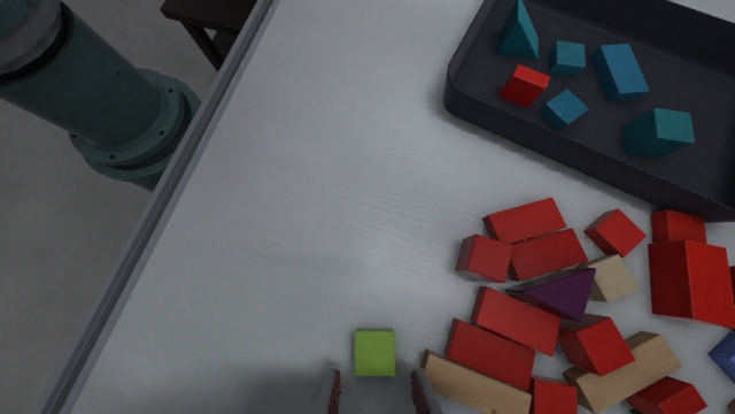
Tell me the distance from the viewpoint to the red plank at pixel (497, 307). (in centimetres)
20cm
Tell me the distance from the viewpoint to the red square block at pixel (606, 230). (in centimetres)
21cm
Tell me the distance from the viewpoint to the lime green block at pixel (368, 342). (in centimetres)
19cm
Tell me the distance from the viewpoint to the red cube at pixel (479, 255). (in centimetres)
19cm
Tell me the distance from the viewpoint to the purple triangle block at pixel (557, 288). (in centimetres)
19cm
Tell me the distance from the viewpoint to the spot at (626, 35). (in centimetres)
28cm
